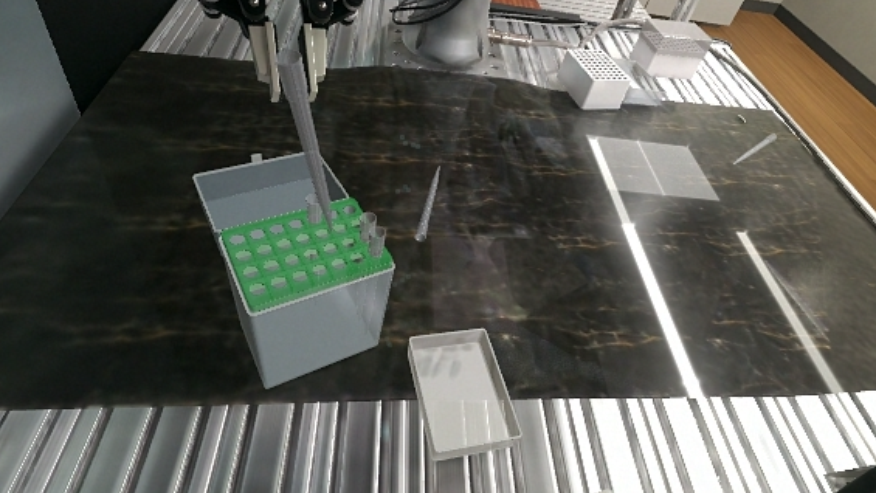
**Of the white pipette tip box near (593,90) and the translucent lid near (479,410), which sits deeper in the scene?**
the white pipette tip box

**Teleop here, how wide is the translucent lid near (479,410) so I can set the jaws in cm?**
8.6 cm

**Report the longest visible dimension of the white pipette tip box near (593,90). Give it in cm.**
18.5 cm

